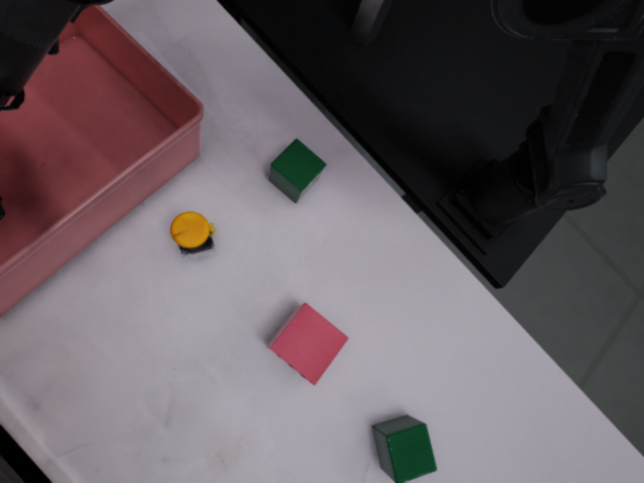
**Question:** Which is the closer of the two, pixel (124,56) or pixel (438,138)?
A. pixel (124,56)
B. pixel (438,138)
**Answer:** A

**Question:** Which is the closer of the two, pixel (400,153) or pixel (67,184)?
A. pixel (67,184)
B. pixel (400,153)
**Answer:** A

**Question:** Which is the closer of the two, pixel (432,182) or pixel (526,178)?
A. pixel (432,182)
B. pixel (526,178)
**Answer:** B

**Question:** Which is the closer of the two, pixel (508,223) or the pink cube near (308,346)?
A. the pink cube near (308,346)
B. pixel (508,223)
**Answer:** A

